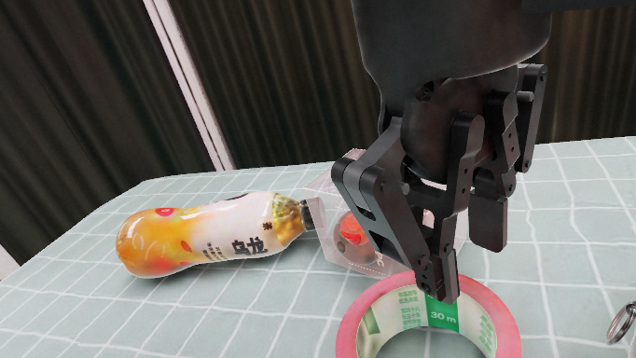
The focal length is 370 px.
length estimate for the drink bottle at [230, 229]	0.178 metres
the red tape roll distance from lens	0.246 metres
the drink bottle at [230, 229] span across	0.057 metres
